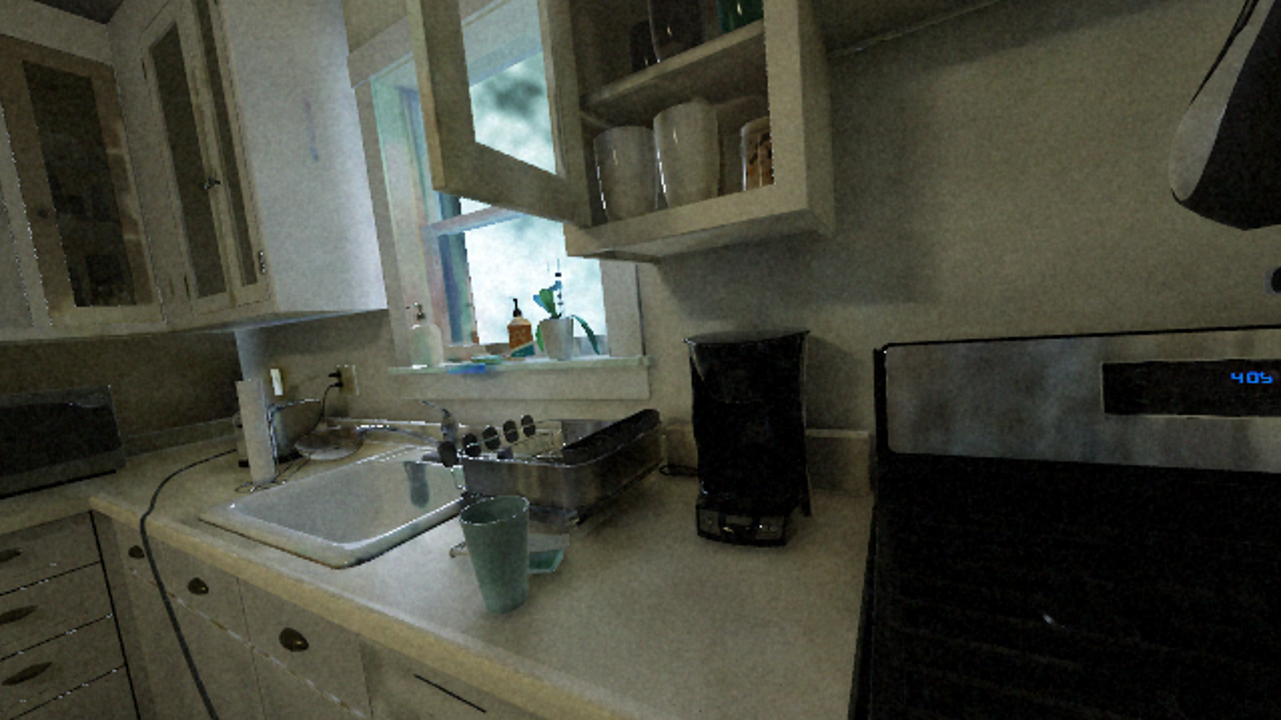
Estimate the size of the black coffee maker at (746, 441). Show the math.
Actual span ≈ 33.1 cm
Edge pixels: (746, 329), (746, 545)
Span in the image = 545 − 329 = 216 px
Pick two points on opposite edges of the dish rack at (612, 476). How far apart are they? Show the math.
Actual span ≈ 41.0 cm
Edge pixels: (445, 466), (641, 475)
Span in the image = √((641 − 445)² + (475 − 466)²) = 196 px
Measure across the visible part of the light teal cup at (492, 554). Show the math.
Actual span ≈ 7.3 cm
Edge pixels: (469, 554), (528, 554)
Span in the image = 528 − 469 = 59 px
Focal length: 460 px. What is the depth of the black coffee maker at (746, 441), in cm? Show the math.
Distance from the camera = focal length × actual span / span in the image = 460 × 33.1 / 216 = 70.5 cm
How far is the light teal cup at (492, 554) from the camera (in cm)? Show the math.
Distance from the camera = focal length × actual span / span in the image = 460 × 7.3 / 59 = 56.9 cm
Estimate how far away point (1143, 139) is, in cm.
64.3
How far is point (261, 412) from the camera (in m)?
1.254
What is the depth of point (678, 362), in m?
1.050
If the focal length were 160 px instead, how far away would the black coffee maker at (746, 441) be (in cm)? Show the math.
Distance from the camera = focal length × actual span / span in the image = 160 × 33.1 / 216 = 24.5 cm
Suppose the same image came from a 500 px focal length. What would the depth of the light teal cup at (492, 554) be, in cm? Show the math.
Distance from the camera = focal length × actual span / span in the image = 500 × 7.3 / 59 = 61.9 cm
